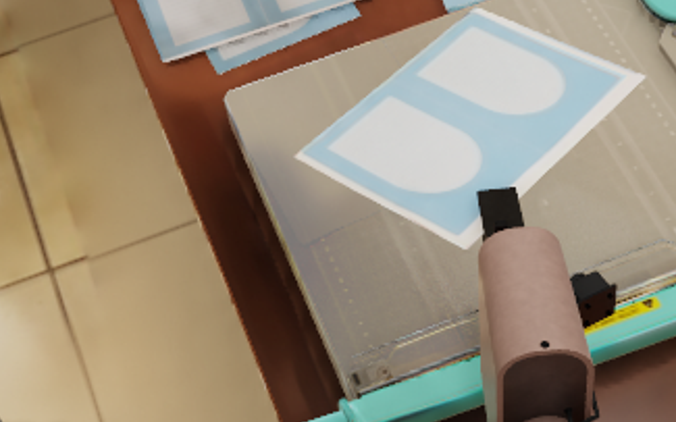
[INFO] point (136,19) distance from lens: 1247 millimeters
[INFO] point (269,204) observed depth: 1064 millimeters
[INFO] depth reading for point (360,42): 1204 millimeters
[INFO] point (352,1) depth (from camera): 1226 millimeters
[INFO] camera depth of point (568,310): 750 millimeters
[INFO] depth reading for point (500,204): 899 millimeters
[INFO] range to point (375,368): 965 millimeters
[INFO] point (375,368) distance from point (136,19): 451 millimeters
